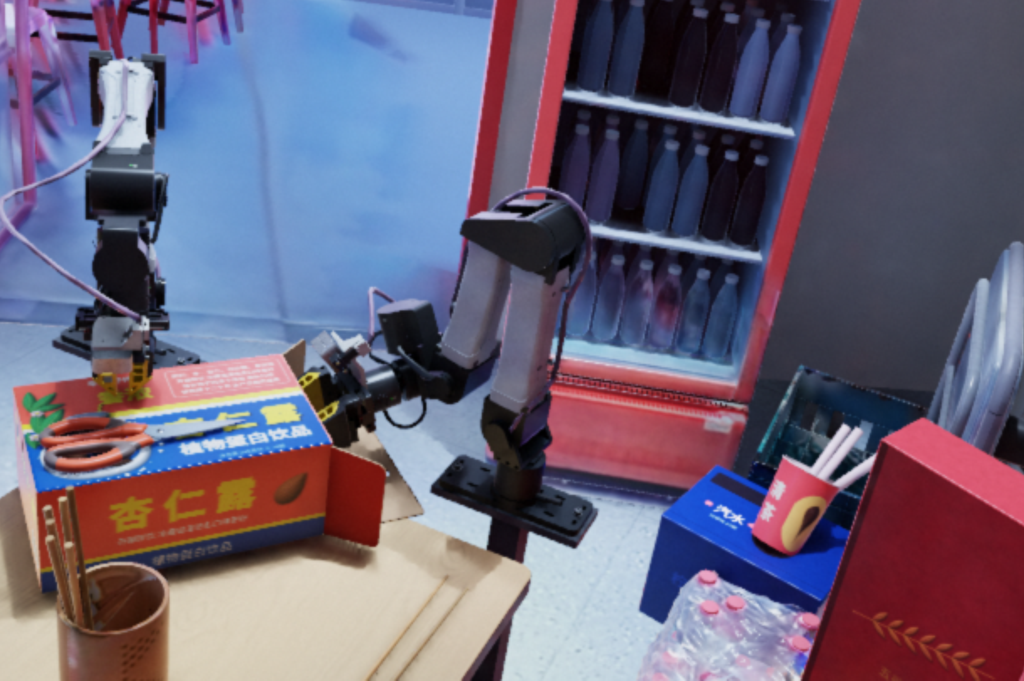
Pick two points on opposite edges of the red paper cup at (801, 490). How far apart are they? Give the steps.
Real size ≈ 26.5 cm
Endpoints: (760, 538), (857, 427)
Size in pixels = √((857 − 760)² + (538 − 427)²) = 147 px
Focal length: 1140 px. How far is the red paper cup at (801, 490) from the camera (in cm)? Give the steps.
Distance from the camera = focal length × real size ÷ size in pixels = 1140 × 26.5 ÷ 147 = 205.5 cm
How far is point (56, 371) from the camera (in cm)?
288.4
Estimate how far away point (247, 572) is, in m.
1.321
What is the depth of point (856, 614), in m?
1.533
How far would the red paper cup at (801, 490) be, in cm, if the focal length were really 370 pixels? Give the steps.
Distance from the camera = focal length × real size ÷ size in pixels = 370 × 26.5 ÷ 147 = 66.7 cm
